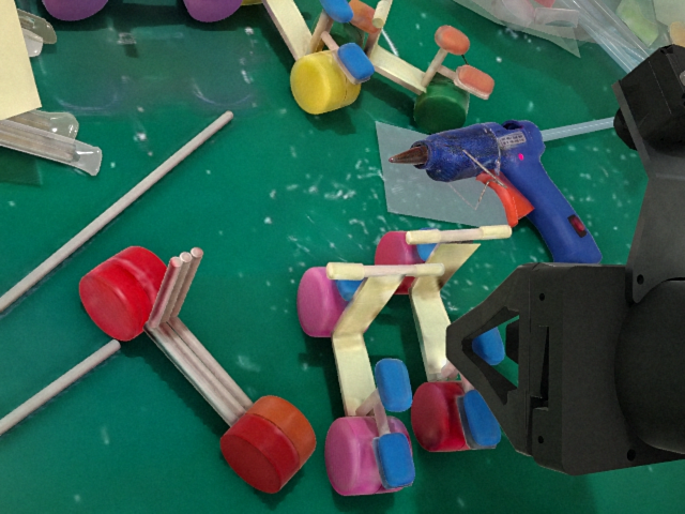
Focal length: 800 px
straight-line distance the blue hot glue gun at [560, 226] to the toy scooter at [354, 298] ... 18.9 cm.
true distance the long stick at [84, 238] to the glue stick at [589, 125] ... 37.0 cm.
camera-to-toy scooter at [354, 298] distance ... 34.7 cm.
measured depth of the glue stick at [589, 125] ... 56.6 cm.
the blue hot glue gun at [560, 226]/the long stick at [84, 238] farther from lens ... The blue hot glue gun.
viewer distance to the surface at [598, 408] ... 25.4 cm.
